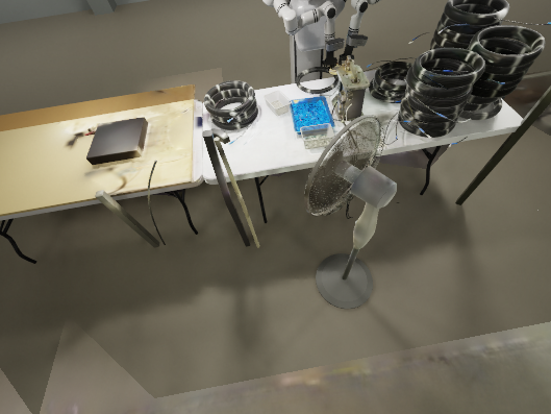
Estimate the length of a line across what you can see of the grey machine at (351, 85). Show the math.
Real size ≈ 31.3 cm
Edge pixels: (345, 121), (355, 64)
Apparent size = √((355 - 345)² + (121 - 64)²) = 58 px
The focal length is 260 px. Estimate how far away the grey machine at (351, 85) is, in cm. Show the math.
Distance = focal length · real size / apparent size = 260 · 31.3 / 58 = 140.3 cm
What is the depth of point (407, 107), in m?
1.39
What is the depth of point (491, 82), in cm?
131.5
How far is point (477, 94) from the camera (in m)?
1.38
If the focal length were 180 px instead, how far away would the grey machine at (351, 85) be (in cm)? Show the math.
Distance = focal length · real size / apparent size = 180 · 31.3 / 58 = 97.1 cm
